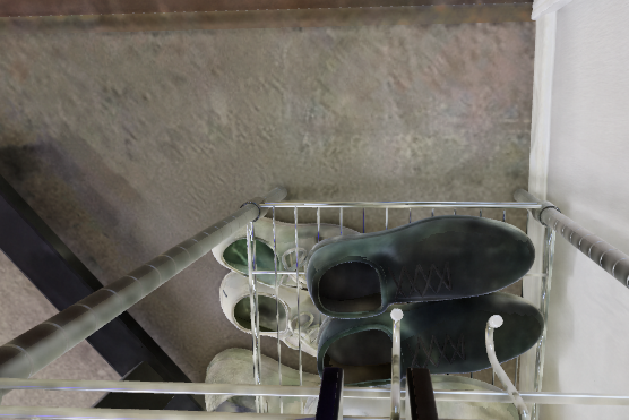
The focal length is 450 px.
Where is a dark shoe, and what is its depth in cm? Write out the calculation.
Location: (466, 242)
Opposite edges: (306, 285), (531, 241)
Span in the image = sqrt((531 - 306)^2 + (285 - 241)^2) = 229 px
Actual span ≈ 27.3 cm
Distance from the camera = focal length * actual span / span in the image = 450 * 27.3 / 229 = 53.6 cm
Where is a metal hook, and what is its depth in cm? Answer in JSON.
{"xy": [395, 390], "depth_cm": 17.8}
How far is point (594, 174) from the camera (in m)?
0.503
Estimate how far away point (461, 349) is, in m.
0.548
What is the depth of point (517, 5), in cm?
67.4
